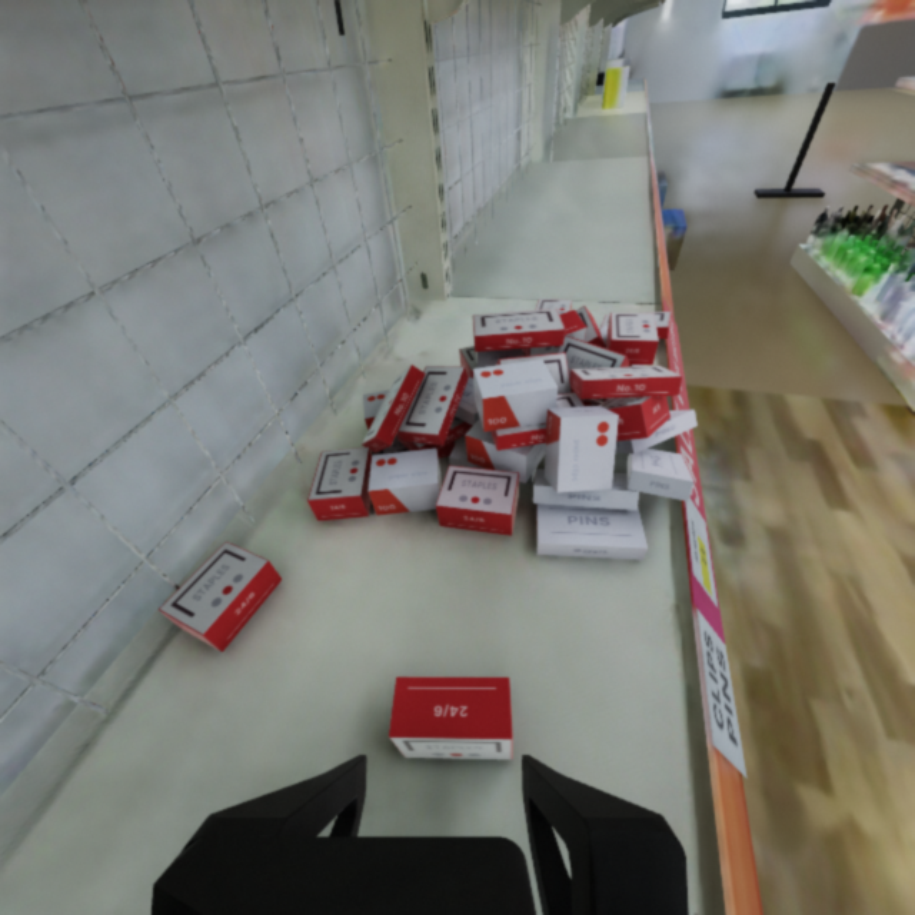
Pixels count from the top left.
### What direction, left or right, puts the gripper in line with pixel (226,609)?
left

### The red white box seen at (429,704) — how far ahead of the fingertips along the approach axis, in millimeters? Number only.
28

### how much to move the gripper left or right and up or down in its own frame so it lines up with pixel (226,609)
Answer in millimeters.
left: 131, up: 37

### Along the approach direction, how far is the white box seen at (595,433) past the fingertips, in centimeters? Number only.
9.4

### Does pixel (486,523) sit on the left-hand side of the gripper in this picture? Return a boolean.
False

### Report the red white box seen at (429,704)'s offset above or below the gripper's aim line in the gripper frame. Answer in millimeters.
up: 11

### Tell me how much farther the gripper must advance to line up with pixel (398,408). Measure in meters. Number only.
0.154

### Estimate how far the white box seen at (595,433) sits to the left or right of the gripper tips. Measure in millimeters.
right: 92

